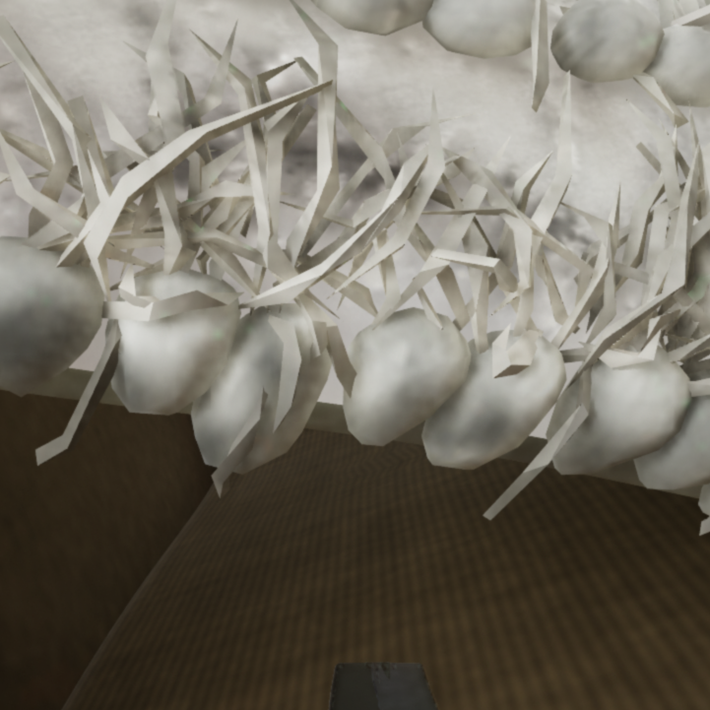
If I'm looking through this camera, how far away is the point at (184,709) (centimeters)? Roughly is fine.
21
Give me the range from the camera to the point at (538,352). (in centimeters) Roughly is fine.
11
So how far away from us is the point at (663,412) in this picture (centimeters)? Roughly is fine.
12
